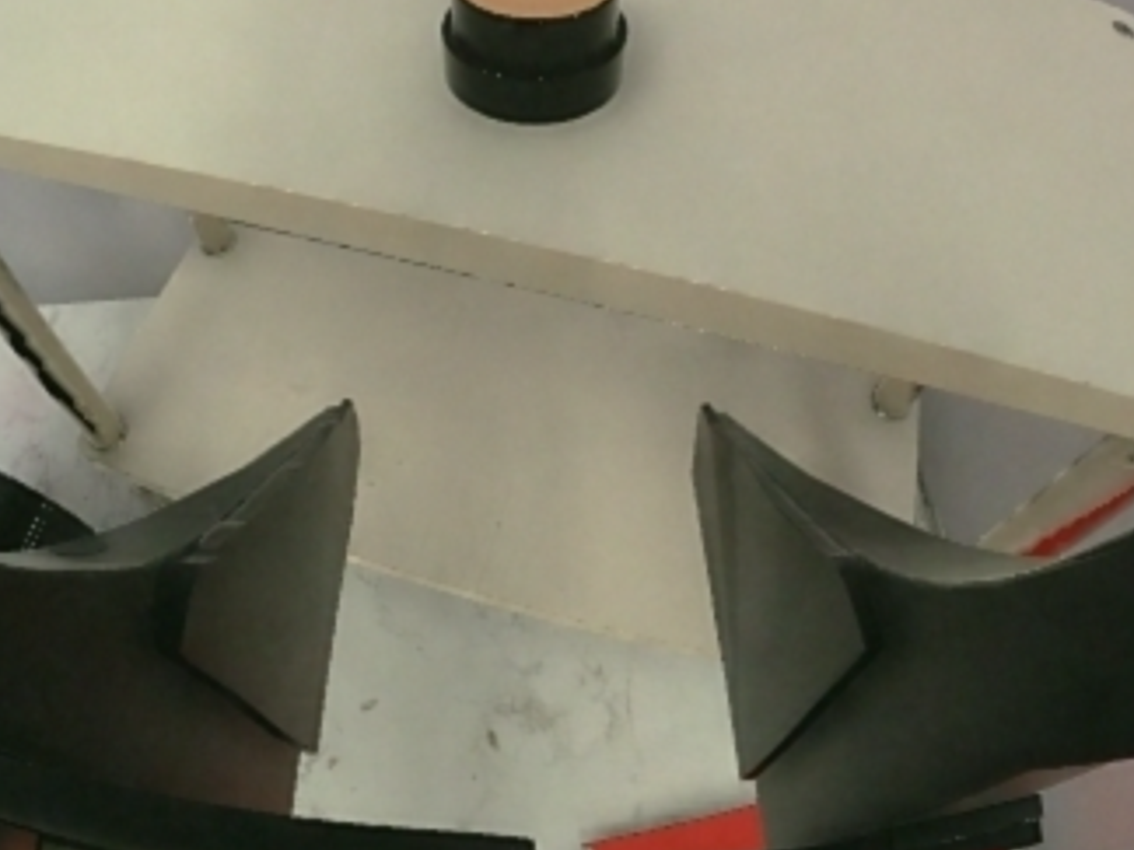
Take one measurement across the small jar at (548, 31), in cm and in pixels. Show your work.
Actual size ≈ 4.6 cm
Opposite edges: (441, 31), (630, 31)
Apparent size = 630 − 441 = 189 px
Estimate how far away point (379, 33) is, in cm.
21.1
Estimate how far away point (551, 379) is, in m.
0.478
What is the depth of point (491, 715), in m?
0.426
